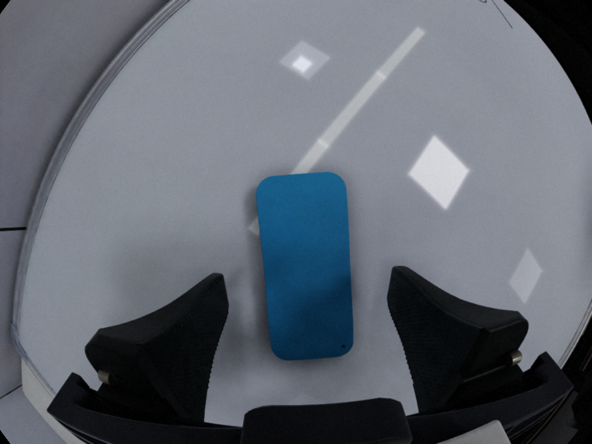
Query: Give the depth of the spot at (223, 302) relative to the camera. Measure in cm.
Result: Roughly 11.3cm.
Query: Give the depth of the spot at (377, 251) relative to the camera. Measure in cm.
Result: It's 14.8cm away.
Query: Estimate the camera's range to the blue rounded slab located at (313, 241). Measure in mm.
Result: It's about 132mm away.
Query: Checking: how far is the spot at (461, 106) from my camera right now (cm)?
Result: 14.4cm from the camera.
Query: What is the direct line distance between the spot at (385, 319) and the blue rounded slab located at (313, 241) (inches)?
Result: ~3.0in
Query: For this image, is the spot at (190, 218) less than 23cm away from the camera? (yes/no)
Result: yes
